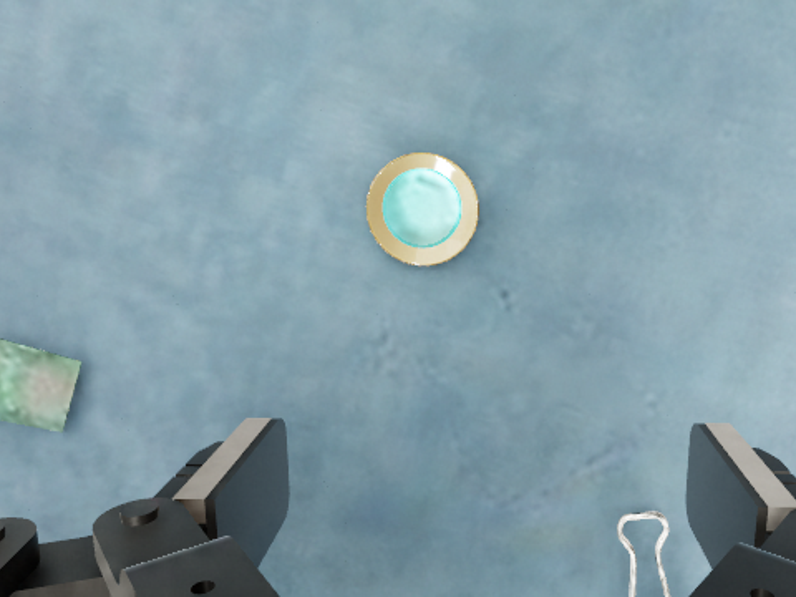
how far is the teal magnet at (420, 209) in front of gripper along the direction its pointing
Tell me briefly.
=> About 44 millimeters, forward only.
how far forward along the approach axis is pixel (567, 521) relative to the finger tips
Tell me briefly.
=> 58 millimeters ahead.
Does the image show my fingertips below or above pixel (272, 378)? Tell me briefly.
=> The fingertips appear below pixel (272, 378) in the image.
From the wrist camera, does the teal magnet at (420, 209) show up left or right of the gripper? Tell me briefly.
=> Going by the photo, left.
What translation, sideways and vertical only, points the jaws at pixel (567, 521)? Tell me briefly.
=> Shift it 24 millimeters to the right and 48 millimeters down.
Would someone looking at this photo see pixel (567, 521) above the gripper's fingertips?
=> No.
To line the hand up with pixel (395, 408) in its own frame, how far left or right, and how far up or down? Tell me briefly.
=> You'd move 28 millimeters to the left and 12 millimeters down.
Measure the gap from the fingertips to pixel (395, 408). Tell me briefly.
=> 65 millimeters, roughly.
